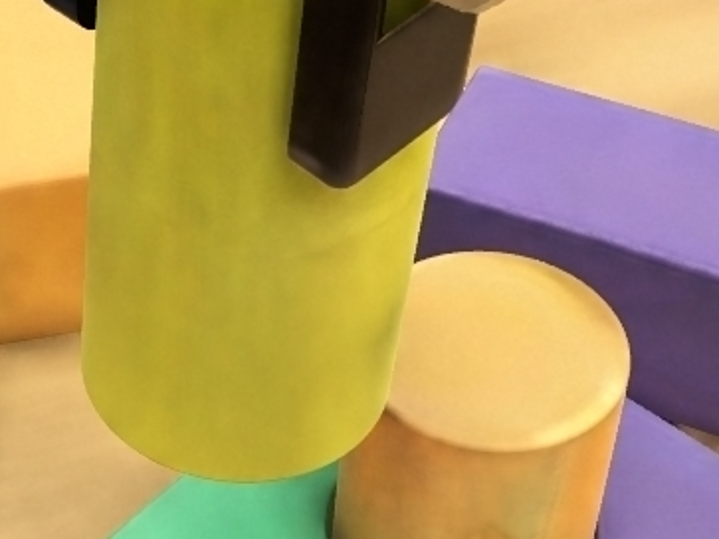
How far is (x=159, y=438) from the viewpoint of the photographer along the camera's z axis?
0.861 feet

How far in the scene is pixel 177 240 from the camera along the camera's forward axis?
24.0cm

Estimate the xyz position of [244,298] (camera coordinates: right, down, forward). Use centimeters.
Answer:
(-1.2, 0.3, 24.3)

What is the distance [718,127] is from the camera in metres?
0.47

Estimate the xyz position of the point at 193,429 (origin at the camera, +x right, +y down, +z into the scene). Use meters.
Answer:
(-0.019, 0.018, 0.259)

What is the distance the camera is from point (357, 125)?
0.22m

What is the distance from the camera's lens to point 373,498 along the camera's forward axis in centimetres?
31.5

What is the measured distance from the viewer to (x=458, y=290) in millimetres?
320

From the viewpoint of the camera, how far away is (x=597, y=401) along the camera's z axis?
306 millimetres

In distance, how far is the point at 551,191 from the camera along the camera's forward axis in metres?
0.39

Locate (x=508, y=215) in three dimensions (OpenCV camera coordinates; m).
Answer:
(0.026, -0.009, 0.390)

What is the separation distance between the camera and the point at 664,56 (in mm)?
488
